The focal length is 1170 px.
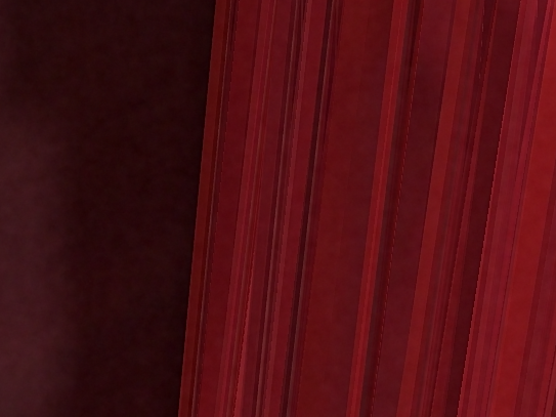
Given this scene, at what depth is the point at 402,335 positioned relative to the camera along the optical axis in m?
0.08

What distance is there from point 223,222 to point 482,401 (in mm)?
32

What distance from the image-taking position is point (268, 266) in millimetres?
89

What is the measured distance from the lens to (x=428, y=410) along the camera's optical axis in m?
0.07

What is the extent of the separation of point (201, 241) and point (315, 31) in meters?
0.03

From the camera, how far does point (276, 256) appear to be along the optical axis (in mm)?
87

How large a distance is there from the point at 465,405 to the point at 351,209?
0.049ft

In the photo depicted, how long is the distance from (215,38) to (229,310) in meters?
0.02

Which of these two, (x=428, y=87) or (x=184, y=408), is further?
(x=184, y=408)

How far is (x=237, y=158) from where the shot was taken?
93 mm

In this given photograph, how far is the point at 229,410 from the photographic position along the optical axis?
0.317ft

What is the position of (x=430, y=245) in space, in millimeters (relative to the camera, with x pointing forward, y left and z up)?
(75, -9, -2)

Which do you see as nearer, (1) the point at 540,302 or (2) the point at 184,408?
(1) the point at 540,302

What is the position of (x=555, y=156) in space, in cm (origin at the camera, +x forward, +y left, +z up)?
(6.1, -1.4, 0.3)

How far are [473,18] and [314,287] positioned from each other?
2.1 centimetres

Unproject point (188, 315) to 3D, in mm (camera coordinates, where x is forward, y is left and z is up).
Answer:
(102, 8, -9)

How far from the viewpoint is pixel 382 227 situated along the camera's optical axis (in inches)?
3.09

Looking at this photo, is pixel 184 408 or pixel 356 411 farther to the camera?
pixel 184 408

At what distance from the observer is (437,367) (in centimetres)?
7.4

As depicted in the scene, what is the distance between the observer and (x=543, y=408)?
63mm
